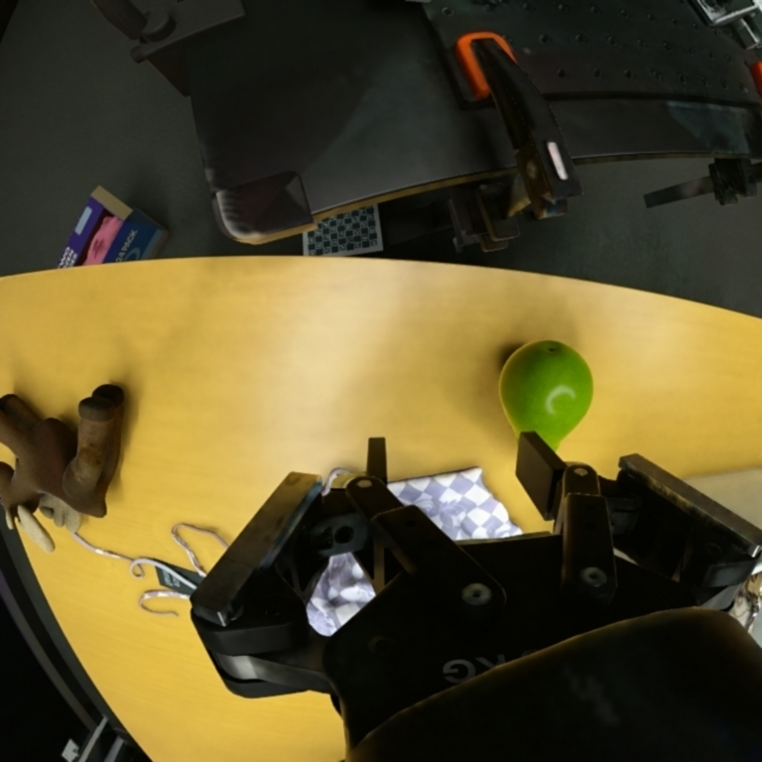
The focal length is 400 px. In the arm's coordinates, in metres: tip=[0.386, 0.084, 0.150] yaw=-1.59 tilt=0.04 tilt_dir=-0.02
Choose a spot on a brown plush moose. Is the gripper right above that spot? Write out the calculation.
Brown plush moose: pixel (61, 480)
Spot straight below the gripper: (421, 384)
Error right in the picture ~ -0.307 m
Error up in the picture ~ -0.068 m
Picture right, in the arm's axes = (cos(yaw), sin(yaw)) = (cos(-1.59), sin(-1.59)) = (-0.019, -1.000)
Picture up, in the arm's axes = (-sin(yaw), cos(yaw)) = (1.000, -0.019)
Move = error right * picture right + error up * picture up = -0.307 * (-0.019, -1.000) + (-0.068) * (1.000, -0.019) = (-0.062, 0.308) m
Goal = tip + move = (0.386, 0.084) + (-0.062, 0.308) = (0.324, 0.392) m
Distance to move = sqrt((-0.062)**2 + 0.308**2) = 0.314 m
Lined up (within 0.02 m)? 0.314 >= 0.02, so no
